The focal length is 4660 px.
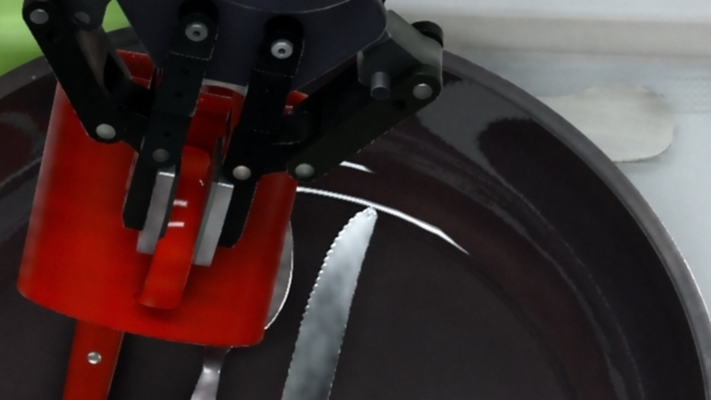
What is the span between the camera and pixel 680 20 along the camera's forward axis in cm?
165.2

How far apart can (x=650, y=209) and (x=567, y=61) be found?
0.111m

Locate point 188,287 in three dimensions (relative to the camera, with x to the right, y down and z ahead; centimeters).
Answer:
(-5.2, 2.7, 145.6)

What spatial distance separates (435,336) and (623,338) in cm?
6.6

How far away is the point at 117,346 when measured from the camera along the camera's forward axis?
1.591 m

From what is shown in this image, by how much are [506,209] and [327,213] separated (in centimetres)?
6.4

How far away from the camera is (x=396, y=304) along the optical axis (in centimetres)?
161.4

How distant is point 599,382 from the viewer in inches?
62.88

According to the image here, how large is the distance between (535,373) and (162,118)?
261 millimetres

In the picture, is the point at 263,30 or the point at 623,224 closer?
the point at 263,30

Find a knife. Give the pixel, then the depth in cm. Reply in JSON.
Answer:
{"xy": [348, 253], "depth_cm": 162.0}

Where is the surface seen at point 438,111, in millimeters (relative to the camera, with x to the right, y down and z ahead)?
(29, -31, 1615)

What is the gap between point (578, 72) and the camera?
166.8 cm

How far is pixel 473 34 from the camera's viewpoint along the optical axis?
1.660m

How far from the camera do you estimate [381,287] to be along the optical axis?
161.8cm

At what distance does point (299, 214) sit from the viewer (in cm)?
163.1

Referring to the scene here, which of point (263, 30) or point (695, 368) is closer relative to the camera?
point (263, 30)
